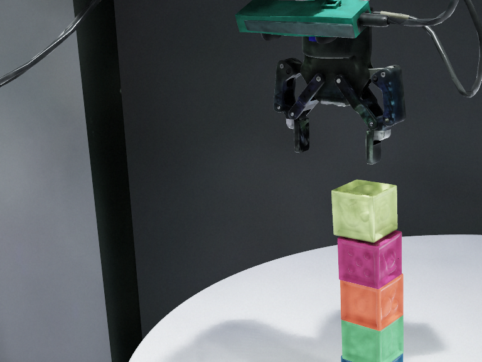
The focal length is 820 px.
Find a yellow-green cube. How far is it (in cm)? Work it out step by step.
Position in the image: (373, 210)
Edge pixels: (332, 211), (397, 211)
Span in the image = 397 − 332 = 65 px
True span ≈ 7.5 cm
Depth = focal length × true span / span in the image = 820 × 7.5 / 65 = 94.6 cm
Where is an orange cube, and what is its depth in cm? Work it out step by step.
Position in the image: (361, 302)
Edge pixels: (340, 303), (403, 301)
Span in the image = √((403 − 340)² + (303 − 301)²) = 63 px
True span ≈ 7.4 cm
Depth = focal length × true span / span in the image = 820 × 7.4 / 63 = 96.3 cm
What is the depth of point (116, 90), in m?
2.149
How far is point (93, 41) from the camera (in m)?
2.057
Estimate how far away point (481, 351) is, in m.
1.105
